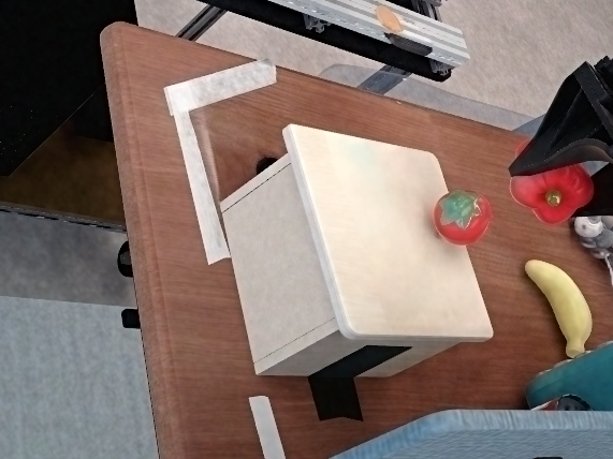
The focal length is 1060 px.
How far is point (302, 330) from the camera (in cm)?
70.0
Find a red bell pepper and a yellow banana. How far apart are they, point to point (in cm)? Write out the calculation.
Red bell pepper: at (557, 194), depth ≈ 67.3 cm
Yellow banana: at (555, 284), depth ≈ 98.8 cm
Gap in the image plane ≈ 12.8 cm
Depth gap = 98.8 - 67.3 = 31.5 cm
Total distance = √(gap in the image plane² + depth gap²) = √(12.8² + 31.5²) = 34.0 cm
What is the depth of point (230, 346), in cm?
72.6
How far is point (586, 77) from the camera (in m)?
0.644
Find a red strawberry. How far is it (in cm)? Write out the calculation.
Position in the image: (451, 219)
Edge pixels: (432, 217), (490, 217)
Size in pixels = 490 - 432 = 58 px
Actual size ≈ 4.0 cm
Distance = focal length × actual size / size in pixels = 1060 × 4.0 / 58 = 73.1 cm
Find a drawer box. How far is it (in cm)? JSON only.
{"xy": [330, 222], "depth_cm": 69.5}
